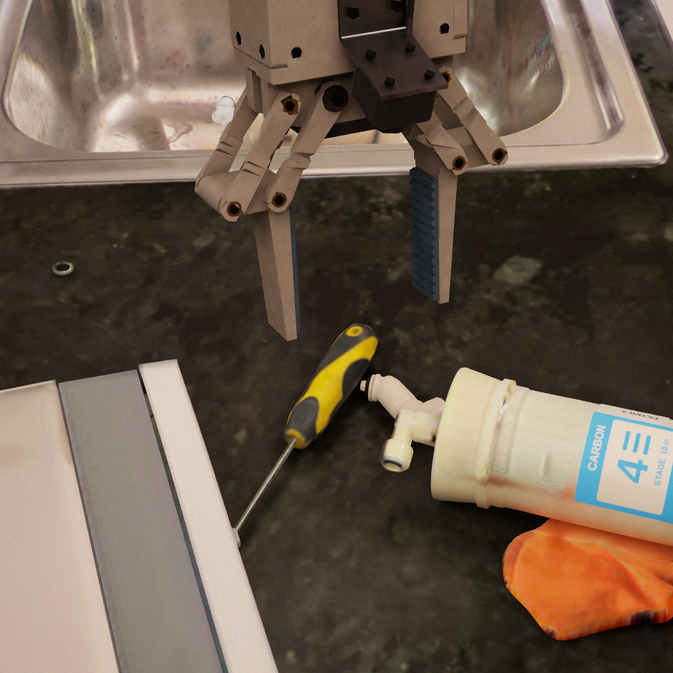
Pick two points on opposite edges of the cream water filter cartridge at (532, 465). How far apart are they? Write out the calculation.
Actual span: about 5.5 cm
Opposite edges: (524, 511), (547, 393)
Span in the image = sqrt((547 - 524)^2 + (511 - 393)^2) = 120 px
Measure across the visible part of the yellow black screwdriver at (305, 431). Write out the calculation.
Actual span: about 1.7 cm
Opposite edges: (287, 419), (316, 438)
Span in the image = sqrt((316 - 287)^2 + (438 - 419)^2) = 35 px
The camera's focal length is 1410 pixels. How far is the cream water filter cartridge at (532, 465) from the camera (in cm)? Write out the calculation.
Distance from the camera = focal length * actual span / span in the image = 1410 * 5.5 / 120 = 64.6 cm
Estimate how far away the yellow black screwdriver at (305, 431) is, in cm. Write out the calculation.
Distance from the camera = focal length * actual span / span in the image = 1410 * 1.7 / 35 = 68.5 cm
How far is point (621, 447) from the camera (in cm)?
62.5
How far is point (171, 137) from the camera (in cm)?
123.0
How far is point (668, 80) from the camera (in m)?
0.975
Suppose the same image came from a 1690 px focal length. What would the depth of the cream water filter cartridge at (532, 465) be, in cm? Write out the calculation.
Distance from the camera = focal length * actual span / span in the image = 1690 * 5.5 / 120 = 77.5 cm
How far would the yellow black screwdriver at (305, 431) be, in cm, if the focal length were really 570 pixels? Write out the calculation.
Distance from the camera = focal length * actual span / span in the image = 570 * 1.7 / 35 = 27.7 cm
